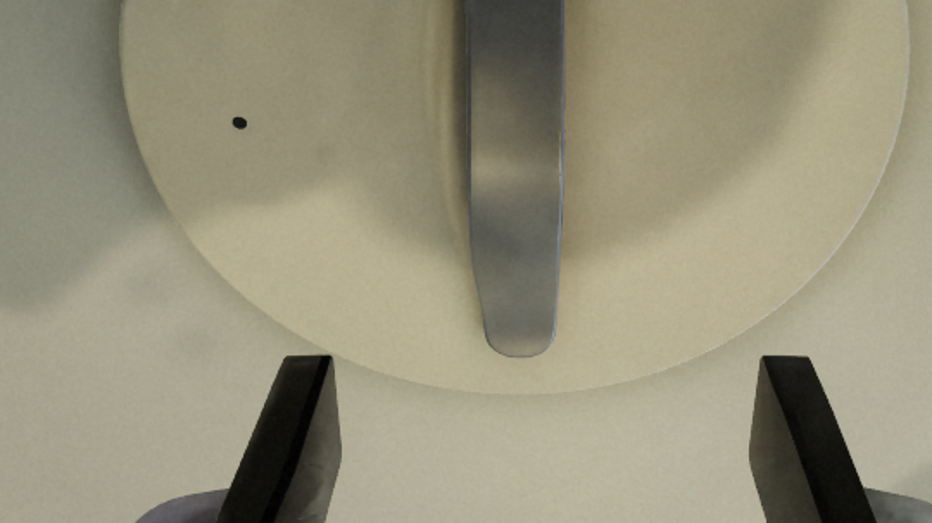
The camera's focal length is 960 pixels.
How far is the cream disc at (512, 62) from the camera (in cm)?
24.1
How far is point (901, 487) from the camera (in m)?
0.353
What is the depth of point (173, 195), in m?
0.262
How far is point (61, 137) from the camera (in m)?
0.270
